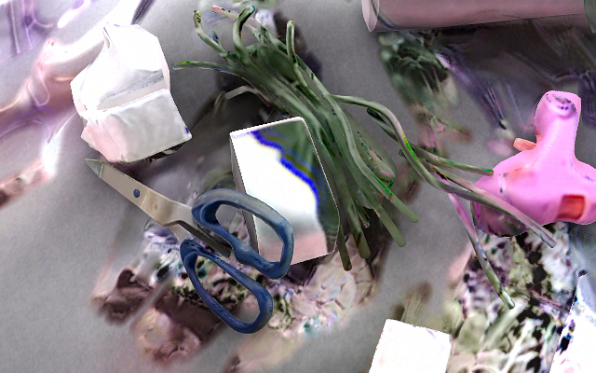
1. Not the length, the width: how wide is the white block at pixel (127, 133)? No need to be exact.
Roughly 4cm.
